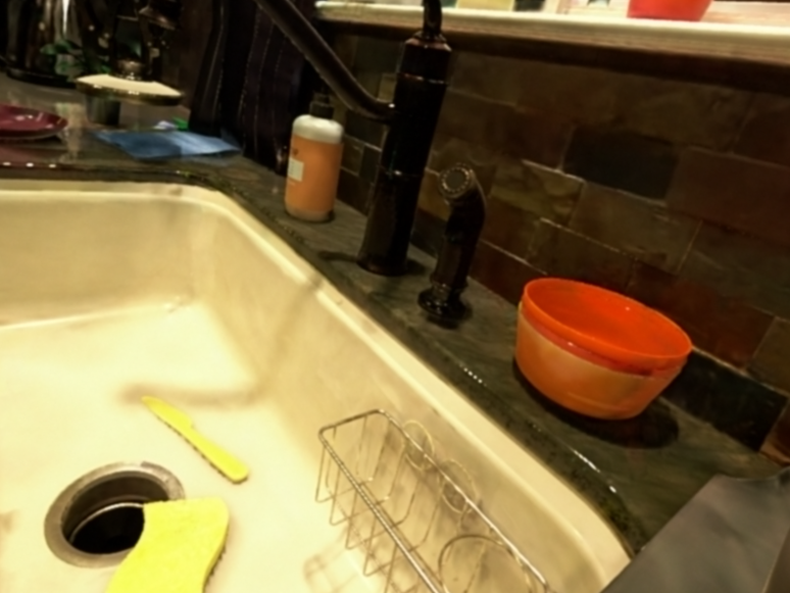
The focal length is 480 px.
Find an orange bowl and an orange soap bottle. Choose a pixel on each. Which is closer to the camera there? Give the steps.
Orange bowl: at (572, 374), depth ≈ 32.5 cm
Orange soap bottle: at (304, 191), depth ≈ 60.1 cm
Compare the depths: 32.5 < 60.1
Closer to the camera: orange bowl
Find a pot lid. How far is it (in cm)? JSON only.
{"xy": [134, 77], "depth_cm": 69.2}
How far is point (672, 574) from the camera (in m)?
0.21
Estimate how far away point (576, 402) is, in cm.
33.3
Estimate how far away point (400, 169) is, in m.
0.47
